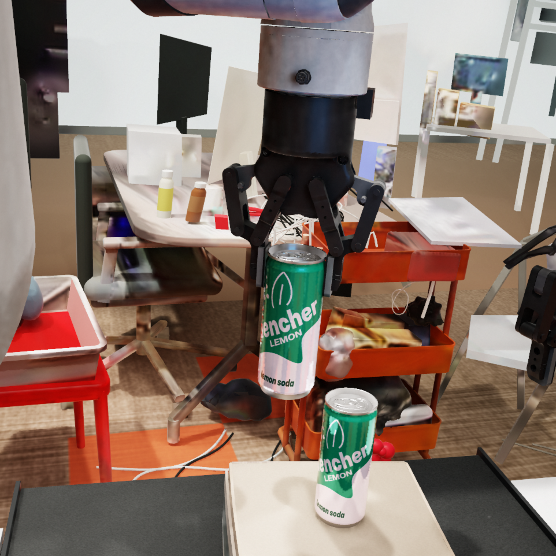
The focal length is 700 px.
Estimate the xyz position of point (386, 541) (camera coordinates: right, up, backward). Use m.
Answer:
(0.106, -0.257, -0.685)

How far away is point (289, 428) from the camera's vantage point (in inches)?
80.77

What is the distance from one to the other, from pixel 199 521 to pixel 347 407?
28.7cm

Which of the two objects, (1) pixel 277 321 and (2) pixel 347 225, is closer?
(1) pixel 277 321

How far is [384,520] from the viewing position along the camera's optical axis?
0.72m

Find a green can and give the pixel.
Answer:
(289, 330)

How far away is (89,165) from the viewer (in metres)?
2.12

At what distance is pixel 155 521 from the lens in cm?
83.6

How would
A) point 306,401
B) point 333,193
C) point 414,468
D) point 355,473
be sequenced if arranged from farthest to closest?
point 306,401 > point 414,468 > point 355,473 > point 333,193

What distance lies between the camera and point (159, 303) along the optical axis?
7.685ft

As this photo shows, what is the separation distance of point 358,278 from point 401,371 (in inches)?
12.04

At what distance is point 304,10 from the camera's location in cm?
43.3

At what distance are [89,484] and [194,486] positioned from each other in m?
0.13

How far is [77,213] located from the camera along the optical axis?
7.110ft

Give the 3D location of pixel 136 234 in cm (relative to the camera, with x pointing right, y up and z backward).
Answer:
(-40.0, 12.4, -197.5)

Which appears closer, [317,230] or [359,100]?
[359,100]

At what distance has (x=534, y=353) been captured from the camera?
0.60 m

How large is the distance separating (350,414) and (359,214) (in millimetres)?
1777
